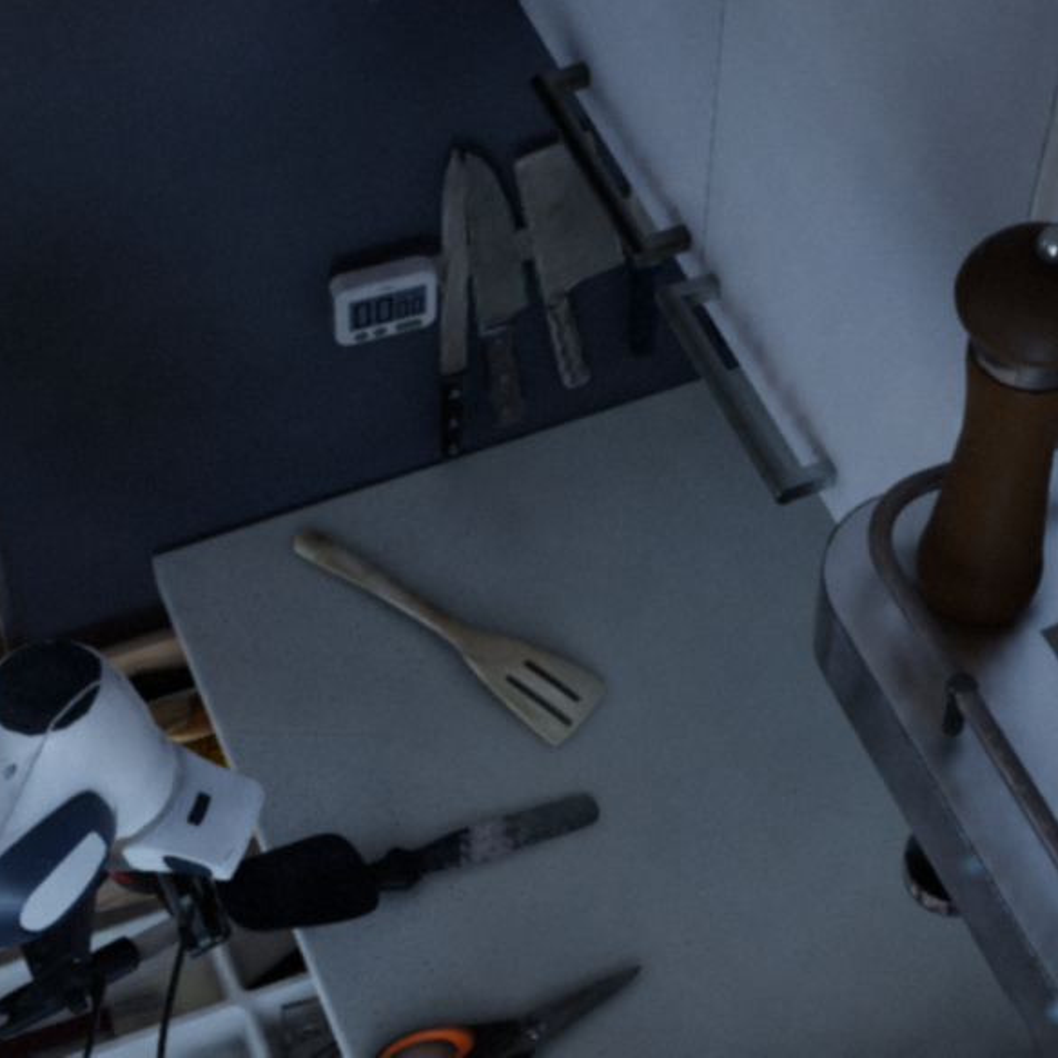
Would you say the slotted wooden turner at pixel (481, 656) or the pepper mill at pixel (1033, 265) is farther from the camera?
Between the slotted wooden turner at pixel (481, 656) and the pepper mill at pixel (1033, 265), the greater distance from the camera belongs to the slotted wooden turner.
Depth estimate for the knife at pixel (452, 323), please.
The camera sees the knife at pixel (452, 323) at a depth of 6.7 ft.
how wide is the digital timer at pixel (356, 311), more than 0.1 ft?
yes
